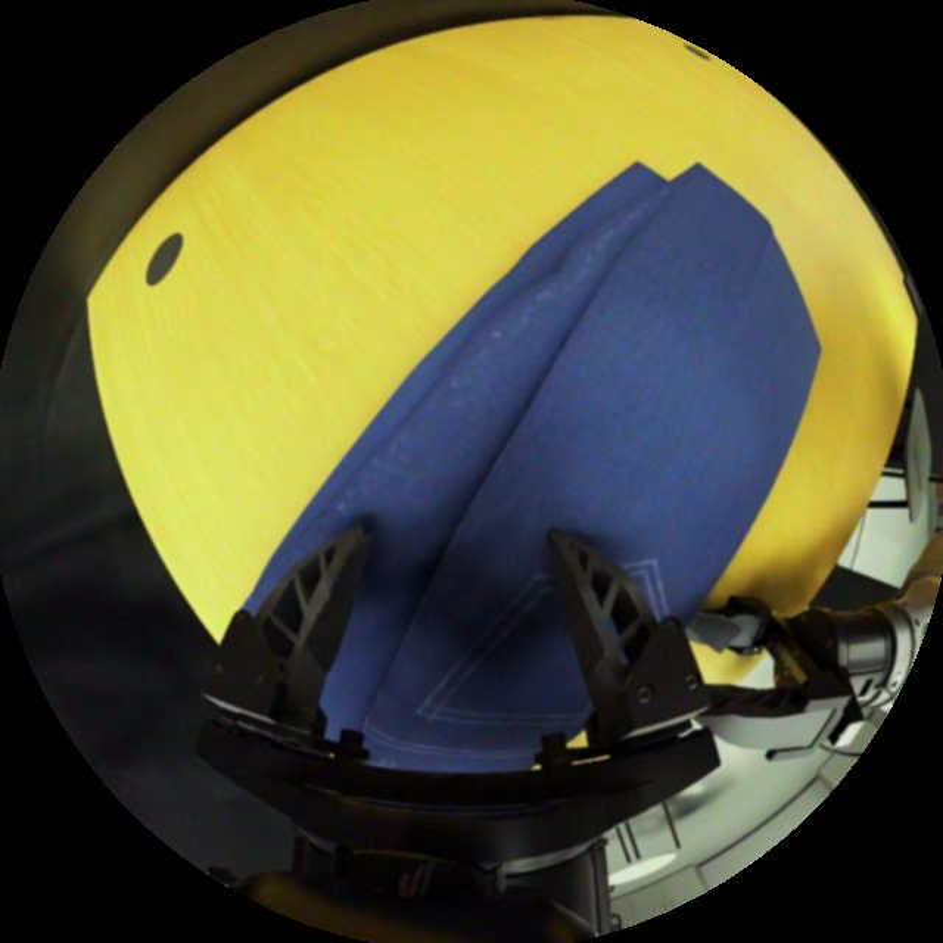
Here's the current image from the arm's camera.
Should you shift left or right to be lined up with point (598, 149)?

right

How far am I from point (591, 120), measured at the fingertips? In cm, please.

around 35 centimetres

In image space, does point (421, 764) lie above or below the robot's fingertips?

below

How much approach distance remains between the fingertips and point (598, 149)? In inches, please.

around 7 inches

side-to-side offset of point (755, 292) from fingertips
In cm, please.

right by 18 centimetres

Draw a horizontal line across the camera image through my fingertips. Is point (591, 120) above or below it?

above

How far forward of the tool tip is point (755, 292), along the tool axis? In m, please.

around 0.06 metres

